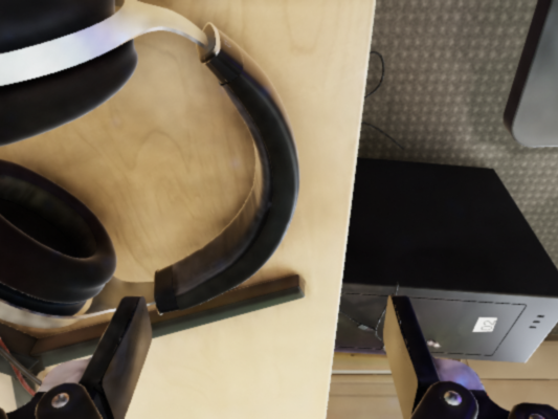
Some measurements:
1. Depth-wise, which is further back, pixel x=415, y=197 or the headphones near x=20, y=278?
Pixel x=415, y=197
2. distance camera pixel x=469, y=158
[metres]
Approx. 1.146 m
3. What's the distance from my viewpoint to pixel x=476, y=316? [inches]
Approx. 33.2 in
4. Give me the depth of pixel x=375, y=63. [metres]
Approx. 0.991 m
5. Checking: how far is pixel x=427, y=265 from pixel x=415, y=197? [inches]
Approx. 8.8 in
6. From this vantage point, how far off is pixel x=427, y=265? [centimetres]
Approx. 84.1 cm
